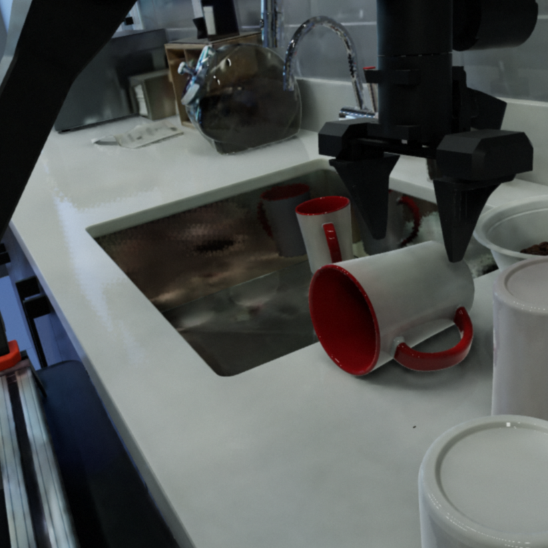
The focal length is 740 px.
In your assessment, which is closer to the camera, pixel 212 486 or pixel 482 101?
pixel 212 486

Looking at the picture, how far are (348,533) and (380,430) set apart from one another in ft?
0.317

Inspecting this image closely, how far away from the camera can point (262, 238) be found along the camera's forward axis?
48.11 inches

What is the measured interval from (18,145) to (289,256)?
2.808 feet

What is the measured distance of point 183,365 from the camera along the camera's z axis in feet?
2.119

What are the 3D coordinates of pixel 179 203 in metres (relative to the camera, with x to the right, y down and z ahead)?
(-0.147, -0.110, 1.143)

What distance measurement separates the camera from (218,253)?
1195mm

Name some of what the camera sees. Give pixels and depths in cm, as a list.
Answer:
- faucet (272, 33): 86.8 cm
- red white mug (376, 304): 53.7 cm

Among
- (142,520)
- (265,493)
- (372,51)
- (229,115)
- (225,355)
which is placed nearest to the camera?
(265,493)

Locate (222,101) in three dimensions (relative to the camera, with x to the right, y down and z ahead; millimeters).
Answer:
(-93, -313, 1314)

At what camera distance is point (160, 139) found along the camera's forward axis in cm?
160.0

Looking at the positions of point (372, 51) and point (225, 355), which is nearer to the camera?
point (225, 355)

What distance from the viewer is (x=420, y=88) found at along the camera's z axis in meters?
0.533

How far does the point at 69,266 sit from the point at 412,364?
539 mm

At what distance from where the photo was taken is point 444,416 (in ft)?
1.683

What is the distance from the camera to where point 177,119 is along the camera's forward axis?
6.010 feet

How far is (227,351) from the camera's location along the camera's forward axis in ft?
3.374

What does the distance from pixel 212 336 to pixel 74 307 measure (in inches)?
11.91
